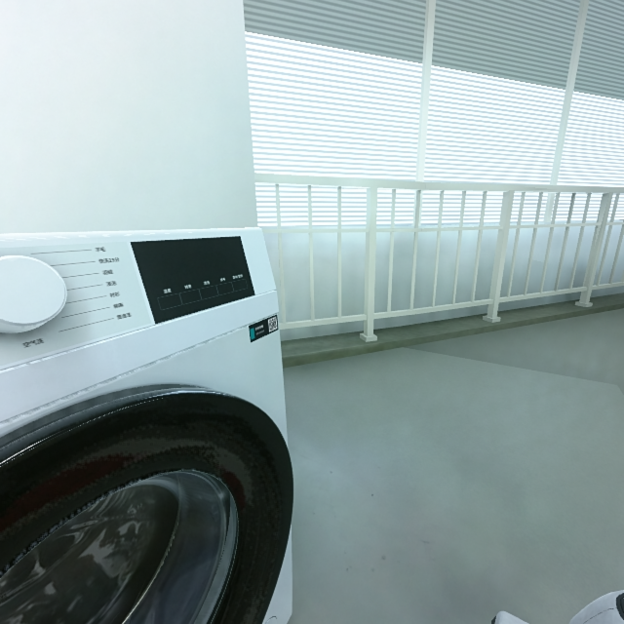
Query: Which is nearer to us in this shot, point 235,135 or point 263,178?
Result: Going with point 235,135.
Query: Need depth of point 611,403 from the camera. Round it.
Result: About 146 cm.
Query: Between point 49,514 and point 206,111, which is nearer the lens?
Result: I'd say point 49,514.
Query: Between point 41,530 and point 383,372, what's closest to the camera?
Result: Point 41,530 is the nearer one.
